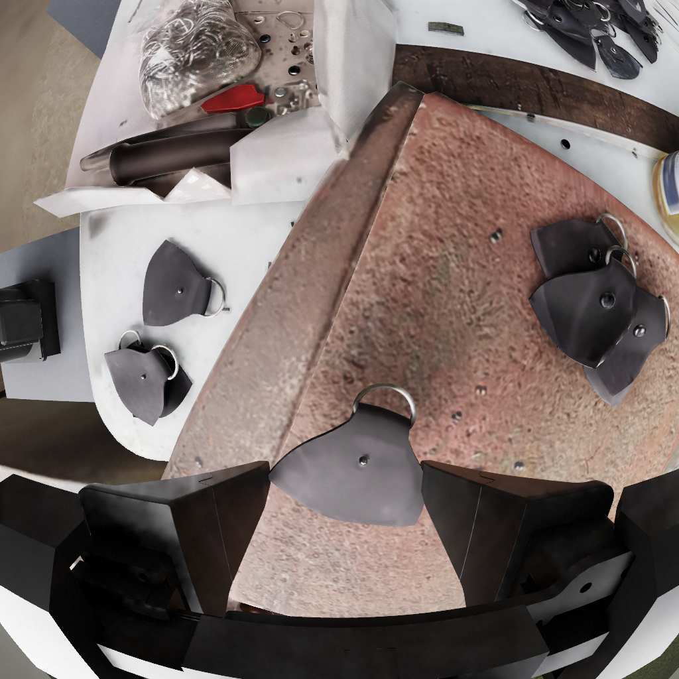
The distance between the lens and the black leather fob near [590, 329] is 0.142 metres.
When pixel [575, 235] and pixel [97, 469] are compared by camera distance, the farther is pixel [97, 469].
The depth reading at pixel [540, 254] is 0.145 metres.
